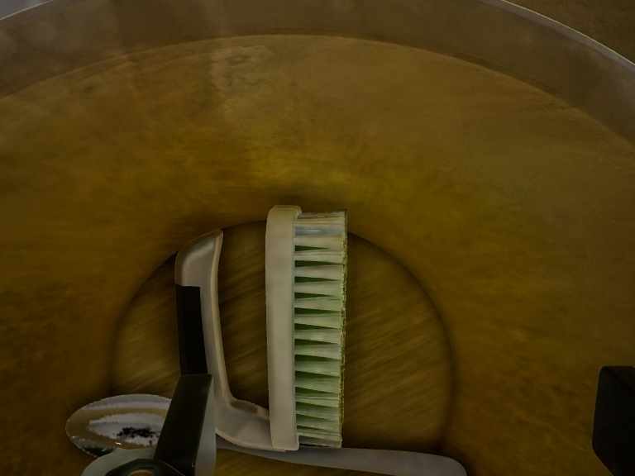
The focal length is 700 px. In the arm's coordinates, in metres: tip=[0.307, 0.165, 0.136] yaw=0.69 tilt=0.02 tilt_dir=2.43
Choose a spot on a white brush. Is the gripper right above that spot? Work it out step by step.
White brush: at (311, 339)
Spot straight below the gripper: (345, 265)
Offset right in the image ≈ -0.015 m
Offset up in the image ≈ -0.023 m
Image right, in the arm's axes = (cos(yaw), sin(yaw)) = (cos(0.69), sin(0.69)) = (0.771, 0.637)
Image up, in the arm's axes = (-sin(yaw), cos(yaw)) = (-0.637, 0.771)
Move = offset right · image right + offset up · image up = -0.015 · (0.771, 0.637) + (-0.023) · (-0.637, 0.771) = (0.003, -0.027) m
New position = tip + move = (0.307, 0.165) + (0.003, -0.027) = (0.310, 0.138) m
Length of the move = √(0.003² + (-0.027)²) = 0.027 m
Lined up (within 0.02 m)? 0.027 ≥ 0.02, so no
